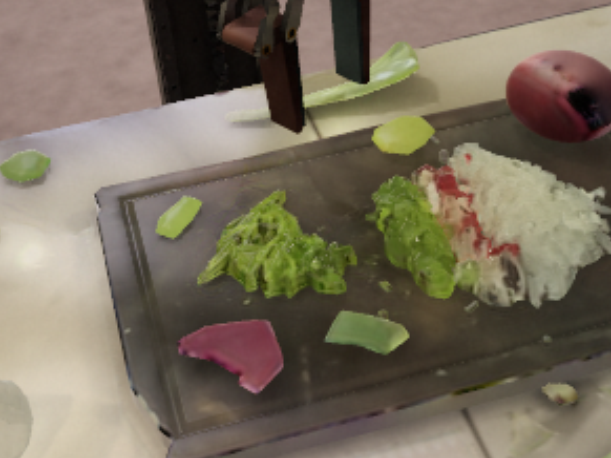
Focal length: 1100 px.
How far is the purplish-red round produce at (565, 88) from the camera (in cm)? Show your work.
Physical span ~ 5.3 cm
Endpoints: (565, 50), (565, 142)
Span in pixels = 142 - 50 = 92 px
Depth = focal length * physical span / span in pixels = 1100 * 5.3 / 92 = 63.4 cm
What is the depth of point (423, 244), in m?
0.58
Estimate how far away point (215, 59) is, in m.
1.26
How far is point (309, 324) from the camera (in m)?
0.55
